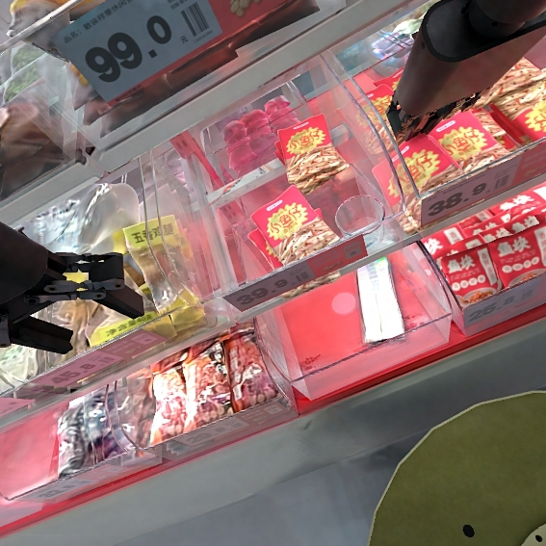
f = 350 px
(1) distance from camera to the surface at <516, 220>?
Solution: 497mm
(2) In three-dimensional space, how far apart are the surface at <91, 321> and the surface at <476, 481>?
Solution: 562mm
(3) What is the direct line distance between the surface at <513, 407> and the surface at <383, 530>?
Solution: 247mm
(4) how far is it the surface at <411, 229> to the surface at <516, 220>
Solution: 202mm
